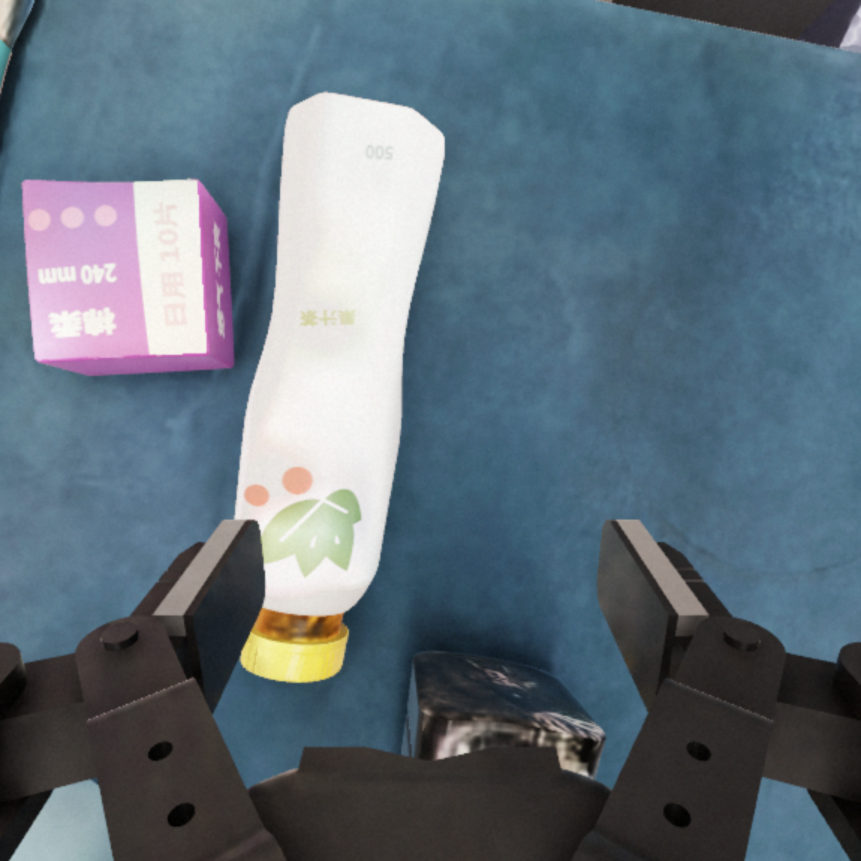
<question>In the image from the wrist camera, what shift lines the gripper up on the white bottle located at [343, 147]?</question>
<answer>left: 3 centimetres; up: 10 centimetres</answer>
<question>Sideways move to line up with the small purple pack, please.</question>
<answer>left: 13 centimetres</answer>
<question>To aim at pixel [831, 92], where should the TCP go, across and up or down?</question>
<answer>right: 20 centimetres; up: 14 centimetres</answer>
<question>Operator check: pixel [74, 327] left or right of TCP?</question>
<answer>left</answer>
<question>How far must the jaws travel forward to reach the level of the white bottle located at [343, 147]?</question>
<answer>about 11 centimetres</answer>
<question>left or right of the gripper, pixel [135, 481]?</question>
<answer>left</answer>
<question>How much up or down, in end-effector terms, separates the jaws' aim from the small purple pack?</question>
<answer>up: 6 centimetres</answer>
